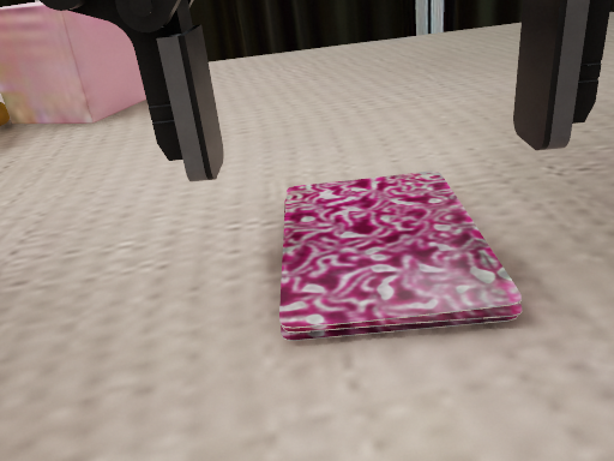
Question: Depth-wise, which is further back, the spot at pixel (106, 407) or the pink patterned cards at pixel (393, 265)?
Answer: The farther one is the pink patterned cards at pixel (393, 265).

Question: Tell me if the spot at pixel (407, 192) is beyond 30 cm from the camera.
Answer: no

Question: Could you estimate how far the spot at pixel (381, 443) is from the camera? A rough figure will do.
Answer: Close to 10 cm.

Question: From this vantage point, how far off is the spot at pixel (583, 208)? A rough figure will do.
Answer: It's 17 cm away.

